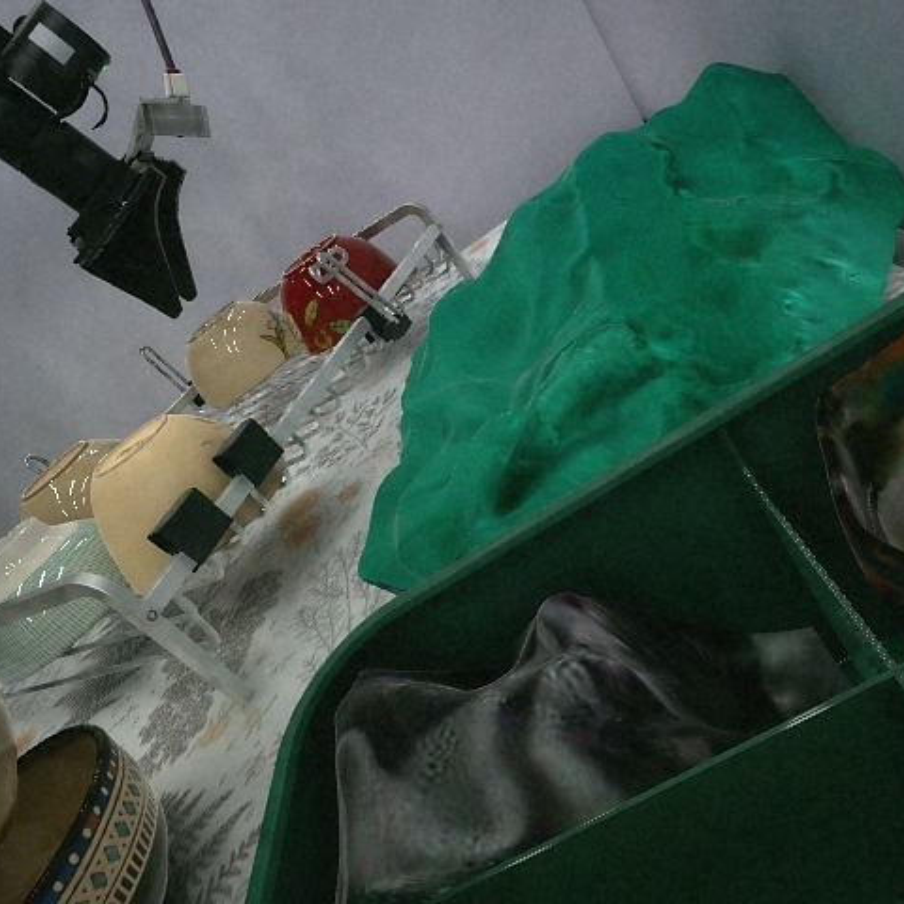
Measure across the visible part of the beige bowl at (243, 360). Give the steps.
Physical size ~ 7.6 cm
Edge pixels: (212, 316), (261, 382)
Apparent size = sqrt((261 - 212)**2 + (382 - 316)**2) = 82 px
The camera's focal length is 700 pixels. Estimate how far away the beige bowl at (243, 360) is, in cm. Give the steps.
Depth = focal length * physical size / apparent size = 700 * 7.6 / 82 = 64.9 cm
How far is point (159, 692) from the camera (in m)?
0.401
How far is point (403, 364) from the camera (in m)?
0.598
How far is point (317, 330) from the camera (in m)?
0.576
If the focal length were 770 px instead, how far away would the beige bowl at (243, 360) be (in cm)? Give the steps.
Depth = focal length * physical size / apparent size = 770 * 7.6 / 82 = 71.4 cm
